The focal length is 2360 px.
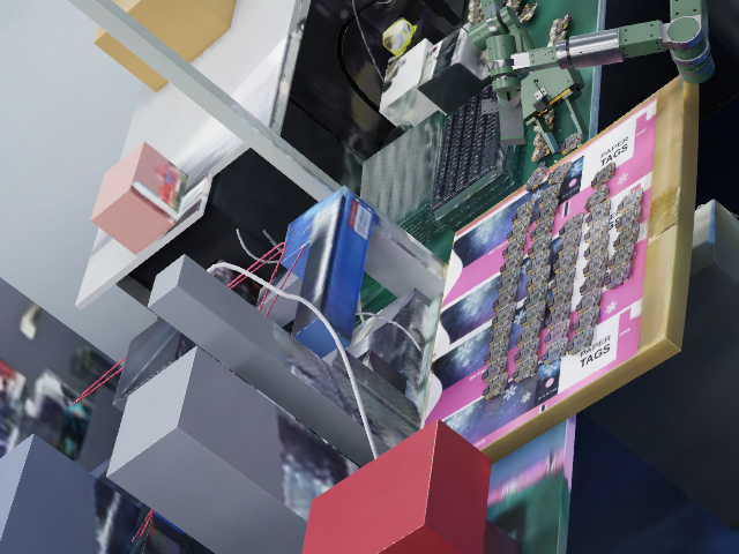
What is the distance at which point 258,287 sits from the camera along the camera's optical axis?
4967 millimetres

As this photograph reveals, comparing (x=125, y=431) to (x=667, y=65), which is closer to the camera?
(x=125, y=431)

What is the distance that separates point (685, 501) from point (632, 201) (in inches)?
42.56

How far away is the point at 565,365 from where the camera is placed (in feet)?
13.51

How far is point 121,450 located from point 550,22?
5.246 feet

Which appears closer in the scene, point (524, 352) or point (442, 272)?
point (524, 352)

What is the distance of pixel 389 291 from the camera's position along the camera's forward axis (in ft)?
16.22

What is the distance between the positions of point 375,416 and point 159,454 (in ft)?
1.68

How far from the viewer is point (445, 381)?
4.42 metres

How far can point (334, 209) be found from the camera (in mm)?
4603

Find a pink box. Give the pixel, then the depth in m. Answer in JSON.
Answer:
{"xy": [154, 188], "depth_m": 4.803}

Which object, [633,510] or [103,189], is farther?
[633,510]

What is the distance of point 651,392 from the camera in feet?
15.43

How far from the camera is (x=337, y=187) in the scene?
15.783 feet

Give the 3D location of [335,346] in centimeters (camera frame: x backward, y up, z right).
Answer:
(-438.8, -13.0, -6.3)

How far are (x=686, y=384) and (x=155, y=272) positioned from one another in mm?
1175

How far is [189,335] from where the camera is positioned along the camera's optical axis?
4.22 metres

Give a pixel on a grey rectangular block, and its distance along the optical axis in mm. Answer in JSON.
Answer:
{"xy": [236, 330], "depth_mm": 4199}

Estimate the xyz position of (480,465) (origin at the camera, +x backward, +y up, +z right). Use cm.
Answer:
(-380.4, -30.5, 18.0)
